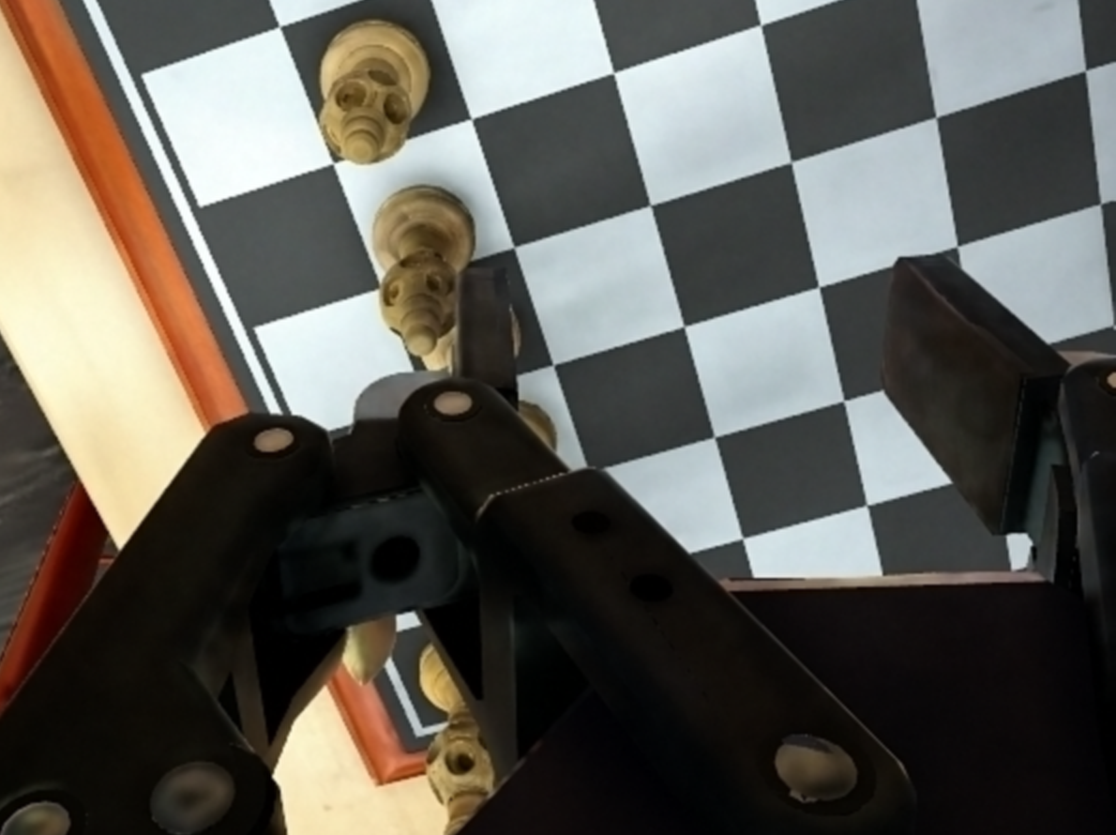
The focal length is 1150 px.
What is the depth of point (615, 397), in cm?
34.3
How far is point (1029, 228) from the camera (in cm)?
32.1
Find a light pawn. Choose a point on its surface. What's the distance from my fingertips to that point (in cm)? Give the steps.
Where the fingertips would meet: pixel (689, 306), depth ≈ 16.9 cm
Light pawn: pixel (360, 123), depth ≈ 24.7 cm
Ahead = object depth - fingertip depth = 24.7 - 16.9 = 7.8 cm
Right of the fingertips ≈ -5.3 cm
Down from the fingertips ≈ -3.6 cm
Straight-line distance = sqrt(ahead^2 + right^2 + down^2) = sqrt(7.8^2 + (-5.3)^2 + (-3.6)^2) = 10.1 cm
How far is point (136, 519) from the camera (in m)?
0.385
